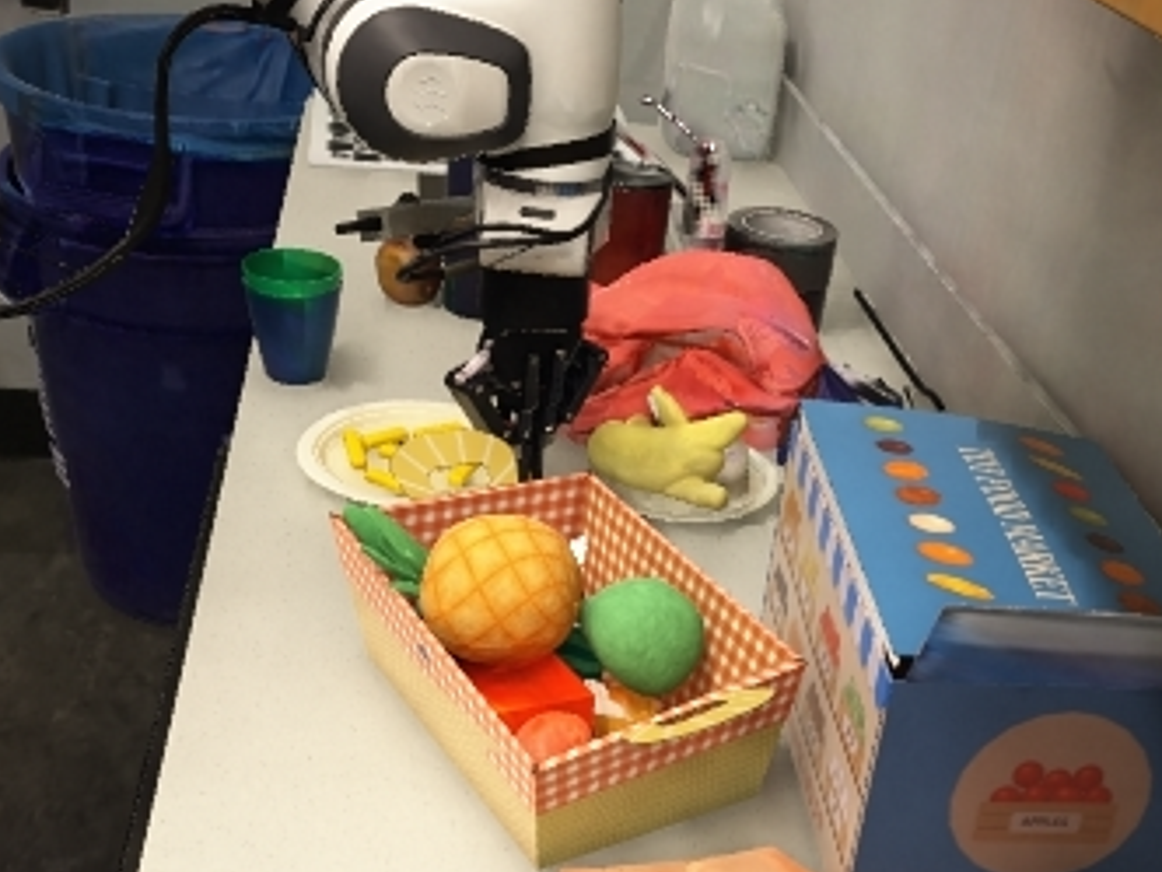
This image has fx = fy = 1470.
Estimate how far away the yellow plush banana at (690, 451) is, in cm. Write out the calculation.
Actual size ≈ 11.3 cm
Edge pixels: (606, 423), (745, 470)
Size in the image = √((745 − 606)² + (470 − 423)²) = 147 px
Depth = focal length × actual size / size in the image = 1470 × 11.3 / 147 = 113.0 cm
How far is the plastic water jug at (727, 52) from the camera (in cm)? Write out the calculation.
Actual size ≈ 15.3 cm
Edge pixels: (665, 44), (783, 61)
Size in the image = √((783 − 665)² + (61 − 44)²) = 119 px
Depth = focal length × actual size / size in the image = 1470 × 15.3 / 119 = 189.0 cm
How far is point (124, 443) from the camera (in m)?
2.19
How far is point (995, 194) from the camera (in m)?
1.27
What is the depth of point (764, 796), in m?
0.86
